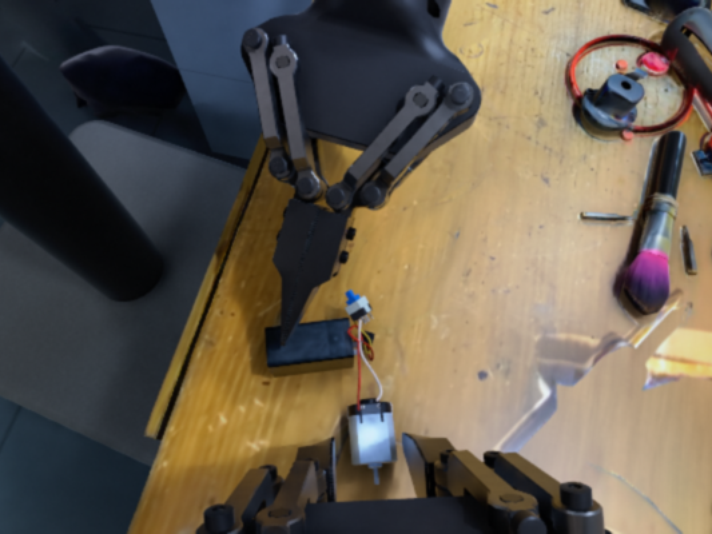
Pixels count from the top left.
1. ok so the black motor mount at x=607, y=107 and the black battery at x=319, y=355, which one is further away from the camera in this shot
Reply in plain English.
I'd go with the black motor mount.
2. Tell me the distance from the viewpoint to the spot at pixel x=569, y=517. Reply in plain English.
4.2 inches or so.
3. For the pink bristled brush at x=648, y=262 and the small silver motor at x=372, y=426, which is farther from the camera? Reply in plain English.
It would be the pink bristled brush.
